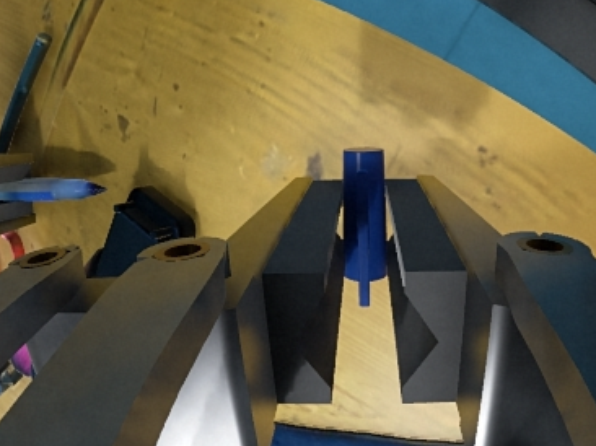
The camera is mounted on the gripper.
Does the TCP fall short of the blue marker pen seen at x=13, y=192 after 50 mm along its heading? yes
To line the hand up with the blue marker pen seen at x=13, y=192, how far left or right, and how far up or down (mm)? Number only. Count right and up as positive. -161, 0
